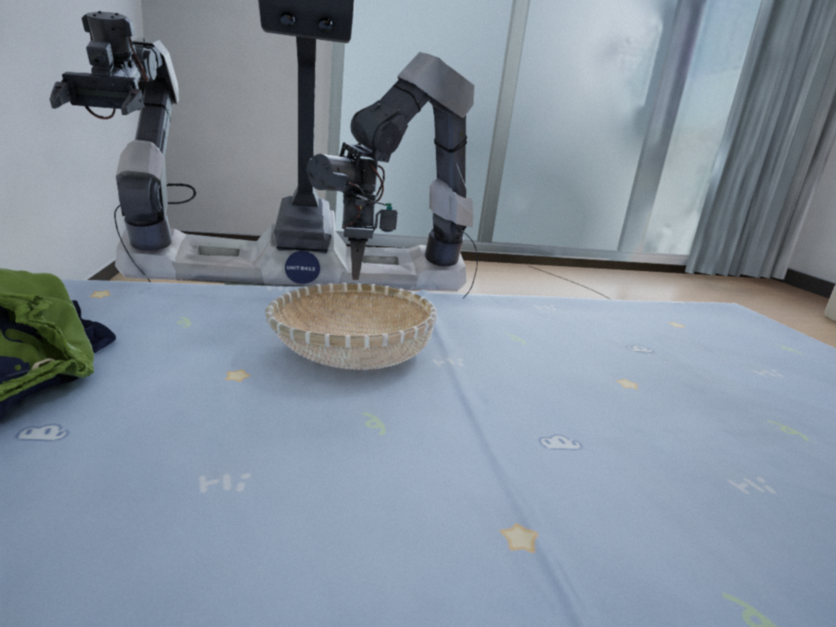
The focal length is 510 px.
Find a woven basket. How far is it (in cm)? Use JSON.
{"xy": [406, 339], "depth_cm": 74.2}
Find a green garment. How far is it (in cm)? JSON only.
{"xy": [53, 309], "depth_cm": 71.0}
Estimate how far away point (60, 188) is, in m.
1.921
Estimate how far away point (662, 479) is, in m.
0.607
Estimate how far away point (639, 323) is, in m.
1.153
